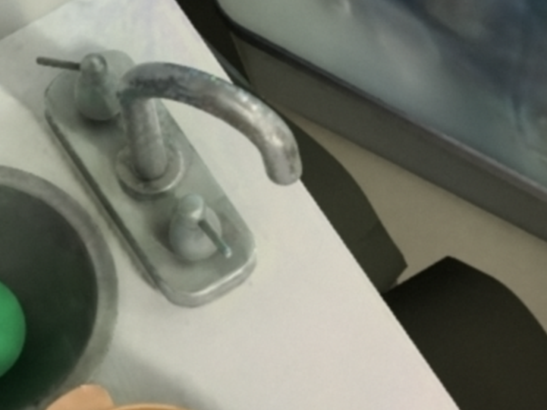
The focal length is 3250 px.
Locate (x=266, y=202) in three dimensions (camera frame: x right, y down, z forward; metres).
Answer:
(-0.004, -0.001, 1.777)

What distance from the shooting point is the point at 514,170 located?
2.571 meters

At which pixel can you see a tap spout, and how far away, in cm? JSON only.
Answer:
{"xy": [277, 157], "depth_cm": 165.2}

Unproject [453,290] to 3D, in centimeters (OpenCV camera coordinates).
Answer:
(12.3, 5.9, 221.6)

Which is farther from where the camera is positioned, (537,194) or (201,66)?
(537,194)

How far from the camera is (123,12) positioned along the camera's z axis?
1.828 meters

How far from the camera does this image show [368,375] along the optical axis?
173.5cm

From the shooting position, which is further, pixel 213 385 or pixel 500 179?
pixel 500 179

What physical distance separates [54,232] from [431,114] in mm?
848

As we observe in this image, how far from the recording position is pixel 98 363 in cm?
174.2

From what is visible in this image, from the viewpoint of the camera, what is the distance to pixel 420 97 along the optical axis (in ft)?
8.558

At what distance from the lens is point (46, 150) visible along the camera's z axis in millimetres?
1796

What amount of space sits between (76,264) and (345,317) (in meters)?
0.155

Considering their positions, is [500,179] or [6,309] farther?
[500,179]

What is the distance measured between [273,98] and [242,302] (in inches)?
39.70

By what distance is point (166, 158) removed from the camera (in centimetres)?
176.4

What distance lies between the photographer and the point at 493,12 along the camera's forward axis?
2634mm

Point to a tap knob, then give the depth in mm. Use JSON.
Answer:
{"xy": [186, 230], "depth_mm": 1721}

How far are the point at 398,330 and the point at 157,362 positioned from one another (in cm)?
13.0
